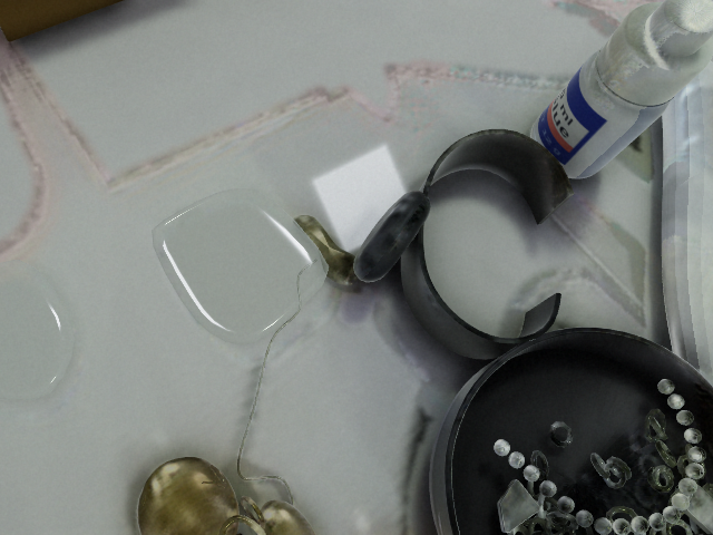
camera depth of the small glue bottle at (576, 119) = 23.1 centimeters
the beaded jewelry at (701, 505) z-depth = 21.2 centimeters
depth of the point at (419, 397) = 22.8 centimeters
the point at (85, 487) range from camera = 20.6 centimeters
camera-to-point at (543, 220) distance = 24.7 centimeters
